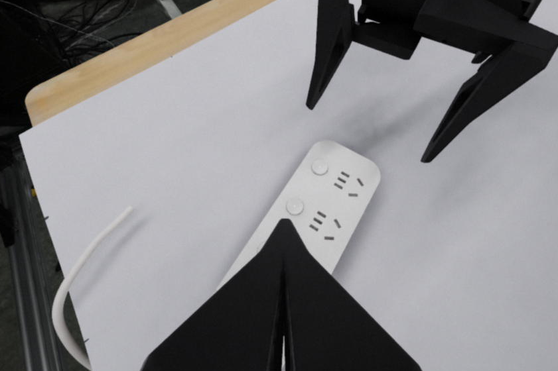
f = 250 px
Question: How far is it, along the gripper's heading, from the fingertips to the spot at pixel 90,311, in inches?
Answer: 1.7 in

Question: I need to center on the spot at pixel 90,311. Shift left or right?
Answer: Left

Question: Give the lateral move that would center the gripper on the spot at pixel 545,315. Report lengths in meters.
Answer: Right 0.201 m

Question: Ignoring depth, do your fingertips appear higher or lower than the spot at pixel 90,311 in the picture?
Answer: Higher

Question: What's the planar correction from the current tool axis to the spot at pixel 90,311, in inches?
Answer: Left 6.4 in / down 5.1 in

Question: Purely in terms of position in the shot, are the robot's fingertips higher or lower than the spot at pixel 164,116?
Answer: Lower

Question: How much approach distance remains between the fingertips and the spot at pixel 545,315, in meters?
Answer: 0.039 m

